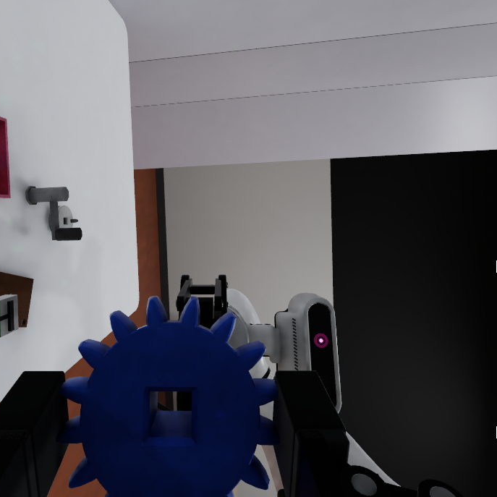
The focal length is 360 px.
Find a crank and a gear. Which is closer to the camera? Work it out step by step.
Crank: at (37, 194), depth ≈ 40.2 cm
Gear: at (175, 352), depth ≈ 7.7 cm
Comparison: 7.7 < 40.2
Answer: gear
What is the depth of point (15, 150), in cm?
38.9
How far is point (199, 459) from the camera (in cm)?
7.3
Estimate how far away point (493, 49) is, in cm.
95.6
